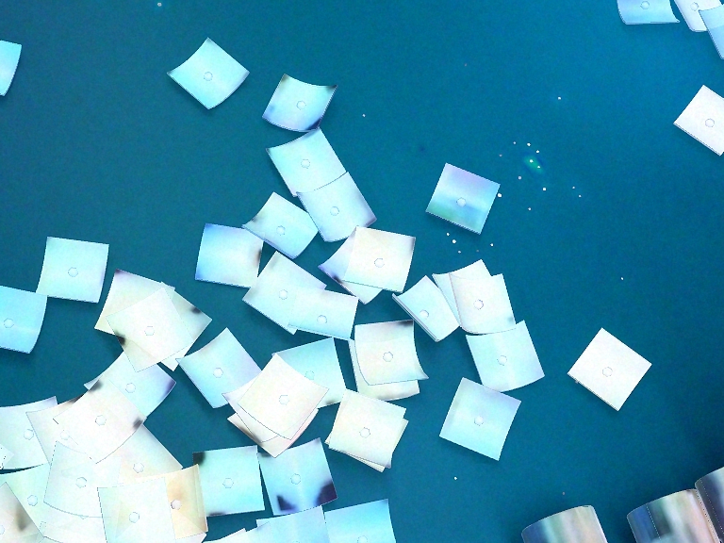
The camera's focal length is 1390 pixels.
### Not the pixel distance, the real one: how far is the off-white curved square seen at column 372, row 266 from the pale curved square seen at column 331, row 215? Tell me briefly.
They're about 1.7 cm apart.

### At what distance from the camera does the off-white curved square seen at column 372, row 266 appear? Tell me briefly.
About 32.5 cm from the camera.

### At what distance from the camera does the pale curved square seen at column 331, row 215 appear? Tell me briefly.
It's roughly 33.2 cm from the lens.

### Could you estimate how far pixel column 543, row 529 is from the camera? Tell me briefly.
Depth: 29.3 cm.

